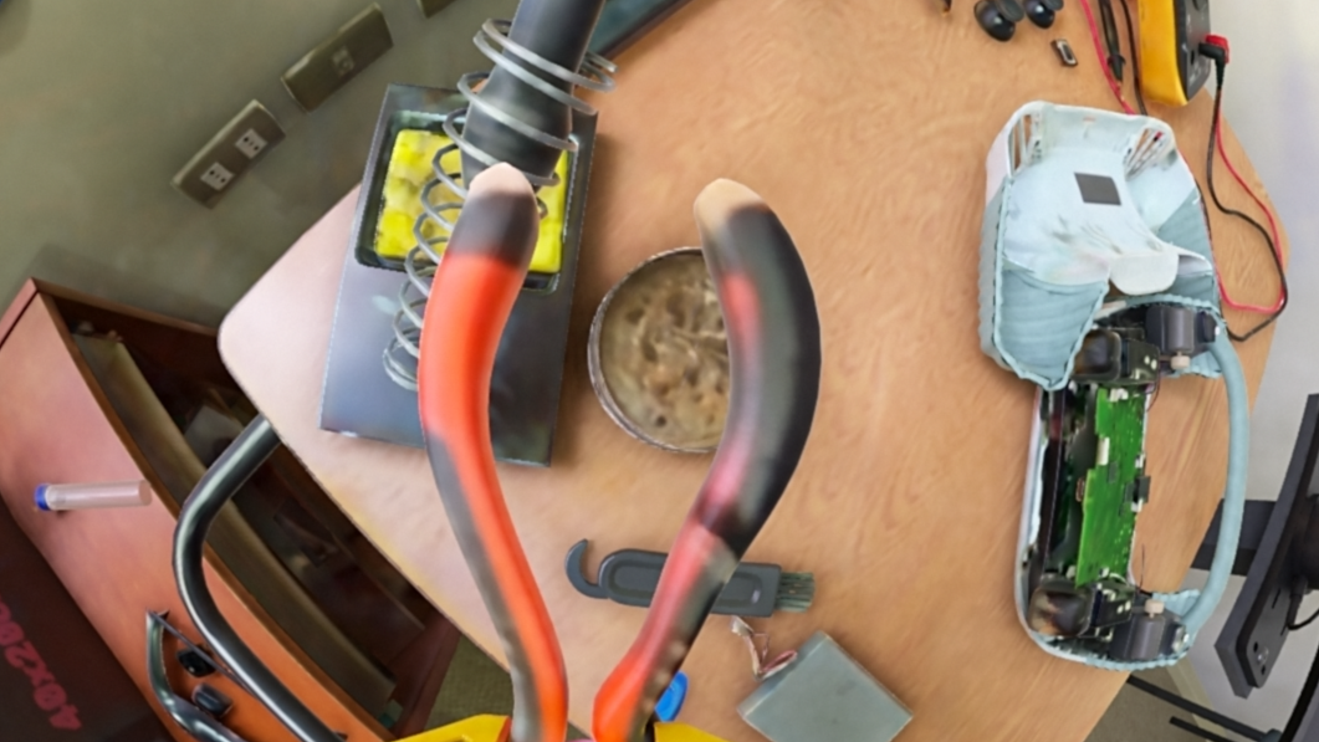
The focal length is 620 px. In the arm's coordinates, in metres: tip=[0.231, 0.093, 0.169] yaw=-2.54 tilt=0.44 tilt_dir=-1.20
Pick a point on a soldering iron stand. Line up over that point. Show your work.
Soldering iron stand: pixel (382, 310)
Spot straight below the gripper: (564, 573)
Error right in the picture ≈ -0.056 m
Error up in the picture ≈ 0.083 m
Picture right, in the arm's axes = (cos(yaw), sin(yaw)) = (cos(-2.54), sin(-2.54)) = (-0.824, -0.566)
Picture up, in the arm's axes = (-sin(yaw), cos(yaw)) = (0.566, -0.824)
Move = error right · picture right + error up · picture up = -0.056 · (-0.824, -0.566) + 0.083 · (0.566, -0.824) = (0.093, -0.037) m
Goal = tip + move = (0.231, 0.093) + (0.093, -0.037) = (0.324, 0.056) m
Length of the move = √(0.093² + (-0.037)²) = 0.100 m
Already lined up (within 0.02 m)? 0.100 ≥ 0.02, so no
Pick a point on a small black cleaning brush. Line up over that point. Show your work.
Small black cleaning brush: pixel (642, 576)
Spot straight below the gripper: (564, 573)
Error right in the picture ≈ 0.025 m
Error up in the picture ≈ 0.000 m
Picture right, in the arm's axes = (cos(yaw), sin(yaw)) = (cos(-2.54), sin(-2.54)) = (-0.824, -0.566)
Picture up, in the arm's axes = (-sin(yaw), cos(yaw)) = (0.566, -0.824)
Move = error right · picture right + error up · picture up = 0.025 · (-0.824, -0.566) + 0.000 · (0.566, -0.824) = (-0.021, -0.014) m
Goal = tip + move = (0.231, 0.093) + (-0.021, -0.014) = (0.210, 0.079) m
Length of the move = √((-0.021)² + (-0.014)²) = 0.025 m
Already lined up (within 0.02 m)? 0.025 ≥ 0.02, so no
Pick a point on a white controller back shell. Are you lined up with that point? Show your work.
White controller back shell: pixel (1077, 165)
Spot straight below the gripper: (564, 573)
Error right in the picture ≈ 0.222 m
Error up in the picture ≈ 0.152 m
Picture right, in the arm's axes = (cos(yaw), sin(yaw)) = (cos(-2.54), sin(-2.54)) = (-0.824, -0.566)
Picture up, in the arm's axes = (-sin(yaw), cos(yaw)) = (0.566, -0.824)
Move = error right · picture right + error up · picture up = 0.222 · (-0.824, -0.566) + 0.152 · (0.566, -0.824) = (-0.097, -0.251) m
Goal = tip + move = (0.231, 0.093) + (-0.097, -0.251) = (0.134, -0.158) m
Length of the move = √((-0.097)² + (-0.251)²) = 0.269 m
Lined up (within 0.02 m)? 0.269 ≥ 0.02, so no
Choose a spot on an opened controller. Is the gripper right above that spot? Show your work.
Opened controller: pixel (1068, 475)
Spot straight below the gripper: (564, 573)
Error right in the picture ≈ 0.196 m
Error up in the picture ≈ 0.020 m
Picture right, in the arm's axes = (cos(yaw), sin(yaw)) = (cos(-2.54), sin(-2.54)) = (-0.824, -0.566)
Picture up, in the arm's axes = (-sin(yaw), cos(yaw)) = (0.566, -0.824)
Move = error right · picture right + error up · picture up = 0.196 · (-0.824, -0.566) + 0.020 · (0.566, -0.824) = (-0.150, -0.127) m
Goal = tip + move = (0.231, 0.093) + (-0.150, -0.127) = (0.081, -0.034) m
Length of the move = √((-0.150)² + (-0.127)²) = 0.197 m
Lined up (within 0.02 m)? 0.197 ≥ 0.02, so no
